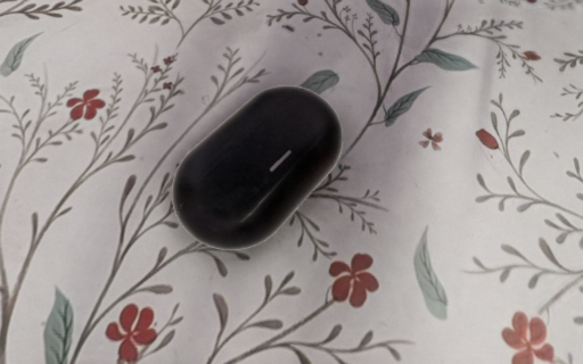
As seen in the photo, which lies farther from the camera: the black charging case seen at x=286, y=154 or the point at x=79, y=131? The point at x=79, y=131
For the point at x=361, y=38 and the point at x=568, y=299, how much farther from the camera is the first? 0.039 m
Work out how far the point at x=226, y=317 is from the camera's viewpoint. 0.108 m
